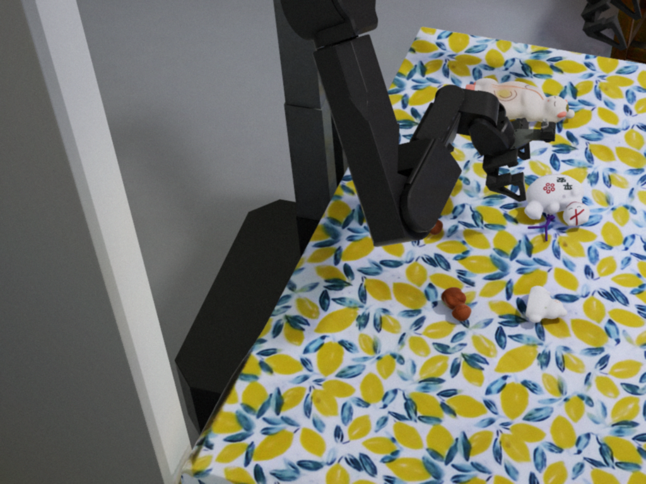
[request] Depth reading at the small brown figurine near x=451, y=296?
[reply] 2.16m.
[request] Depth reading at the white cat figurine near x=540, y=195?
[reply] 2.30m.
[request] Depth reading at the small white animal figurine near x=553, y=307?
[reply] 2.13m.
[request] Depth reading at point x=503, y=108?
[reply] 2.19m.
[request] Depth reading at point x=311, y=188?
[reply] 2.49m.
[request] Depth reading at point x=474, y=125?
[reply] 2.14m.
[request] Estimate how far from the lens point x=325, y=164 is.
[reply] 2.42m.
